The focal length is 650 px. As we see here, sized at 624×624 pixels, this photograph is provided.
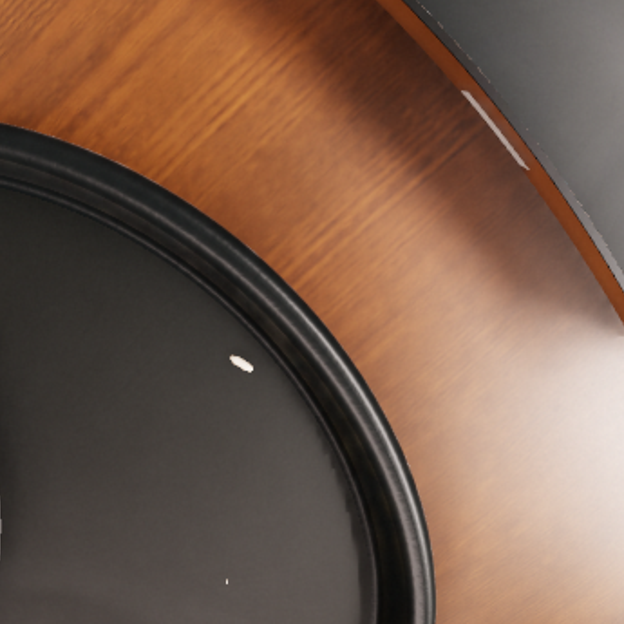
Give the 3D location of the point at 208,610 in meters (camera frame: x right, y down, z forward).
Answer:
(-0.033, 0.101, 0.202)

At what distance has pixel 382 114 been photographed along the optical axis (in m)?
0.172

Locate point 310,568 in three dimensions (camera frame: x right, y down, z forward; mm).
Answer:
(1, 82, 199)

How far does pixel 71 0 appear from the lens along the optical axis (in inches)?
6.32

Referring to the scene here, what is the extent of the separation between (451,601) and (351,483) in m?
0.063

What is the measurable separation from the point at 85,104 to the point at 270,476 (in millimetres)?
121

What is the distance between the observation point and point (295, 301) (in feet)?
0.522

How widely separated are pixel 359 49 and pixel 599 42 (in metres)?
0.069

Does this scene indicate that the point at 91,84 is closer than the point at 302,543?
Yes

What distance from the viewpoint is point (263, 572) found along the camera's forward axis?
0.199 metres

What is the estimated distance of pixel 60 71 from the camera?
0.165 m

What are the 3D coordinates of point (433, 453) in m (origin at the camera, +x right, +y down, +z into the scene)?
(0.038, 0.042, 0.195)

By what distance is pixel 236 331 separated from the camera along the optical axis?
18.0cm

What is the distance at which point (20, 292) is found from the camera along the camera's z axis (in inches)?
6.88

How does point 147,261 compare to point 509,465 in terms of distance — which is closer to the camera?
point 147,261

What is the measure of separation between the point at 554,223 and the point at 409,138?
0.048m

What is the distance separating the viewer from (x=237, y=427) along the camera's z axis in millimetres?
187

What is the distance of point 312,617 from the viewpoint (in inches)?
8.04

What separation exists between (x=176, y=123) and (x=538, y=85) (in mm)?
100

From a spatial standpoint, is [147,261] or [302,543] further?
[302,543]

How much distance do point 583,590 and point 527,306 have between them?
10.9 centimetres
